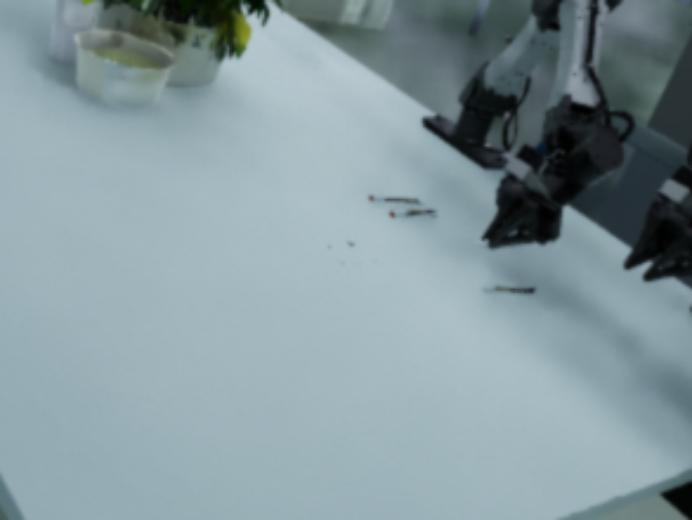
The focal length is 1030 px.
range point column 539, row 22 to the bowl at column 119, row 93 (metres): 0.7
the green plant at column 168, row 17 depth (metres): 1.8
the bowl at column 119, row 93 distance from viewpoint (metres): 1.6
